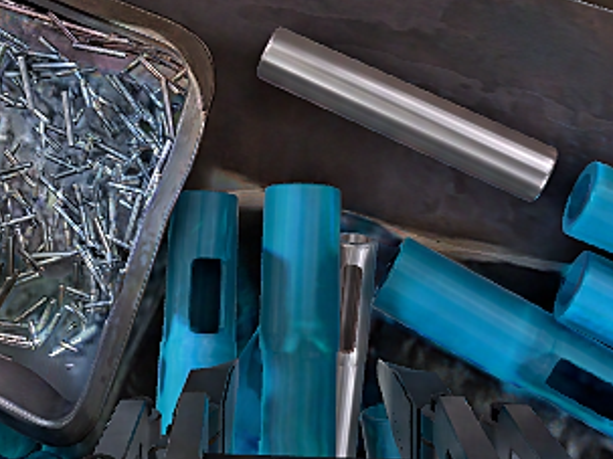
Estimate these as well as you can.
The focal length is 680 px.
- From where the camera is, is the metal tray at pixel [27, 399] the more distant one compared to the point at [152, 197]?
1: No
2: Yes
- 2
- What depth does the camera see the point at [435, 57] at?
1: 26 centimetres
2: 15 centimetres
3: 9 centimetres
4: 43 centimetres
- 1
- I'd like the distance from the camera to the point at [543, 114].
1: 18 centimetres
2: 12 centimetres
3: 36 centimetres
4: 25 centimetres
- 4
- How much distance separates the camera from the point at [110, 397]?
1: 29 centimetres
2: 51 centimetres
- 1
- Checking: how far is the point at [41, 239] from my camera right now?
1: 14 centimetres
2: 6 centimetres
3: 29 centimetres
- 3
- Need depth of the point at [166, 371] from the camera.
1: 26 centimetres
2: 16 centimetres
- 1
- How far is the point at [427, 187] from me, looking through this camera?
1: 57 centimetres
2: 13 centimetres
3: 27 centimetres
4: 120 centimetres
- 3
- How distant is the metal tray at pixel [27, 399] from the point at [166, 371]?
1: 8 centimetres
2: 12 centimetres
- 1
